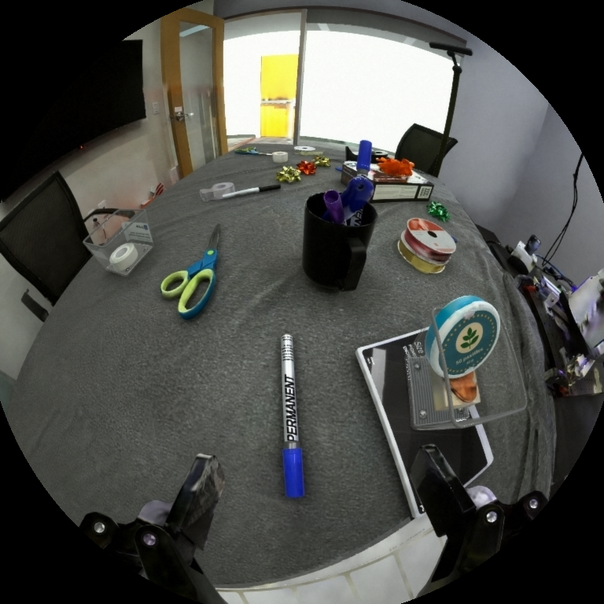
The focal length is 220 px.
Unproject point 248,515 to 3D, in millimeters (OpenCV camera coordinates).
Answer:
(-48, 190, 124)

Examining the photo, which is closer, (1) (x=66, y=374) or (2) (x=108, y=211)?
(1) (x=66, y=374)

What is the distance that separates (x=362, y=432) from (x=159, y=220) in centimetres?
52.5

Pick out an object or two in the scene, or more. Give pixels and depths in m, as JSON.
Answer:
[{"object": "round turquoise container", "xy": [469, 327], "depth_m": 0.139}, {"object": "black mug", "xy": [329, 267], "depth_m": 0.246}, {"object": "clear container", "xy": [501, 388], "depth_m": 0.136}]

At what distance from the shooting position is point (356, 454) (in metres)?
0.167

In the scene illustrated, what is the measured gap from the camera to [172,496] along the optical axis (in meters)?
0.122

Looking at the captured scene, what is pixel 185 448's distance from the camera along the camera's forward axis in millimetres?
157

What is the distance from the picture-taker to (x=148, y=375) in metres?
0.196

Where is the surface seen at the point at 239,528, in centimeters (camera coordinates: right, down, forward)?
(-5.6, 20.3, 11.4)

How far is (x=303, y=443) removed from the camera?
173mm

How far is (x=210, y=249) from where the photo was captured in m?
0.312

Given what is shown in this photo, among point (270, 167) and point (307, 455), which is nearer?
point (307, 455)

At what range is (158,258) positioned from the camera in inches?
12.27

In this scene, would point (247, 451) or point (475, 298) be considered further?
point (247, 451)

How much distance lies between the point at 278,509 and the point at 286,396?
0.368ft

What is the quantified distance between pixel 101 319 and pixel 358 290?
0.387 m

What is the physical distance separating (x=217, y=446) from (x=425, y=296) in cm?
33.0

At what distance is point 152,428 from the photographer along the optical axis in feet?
0.533
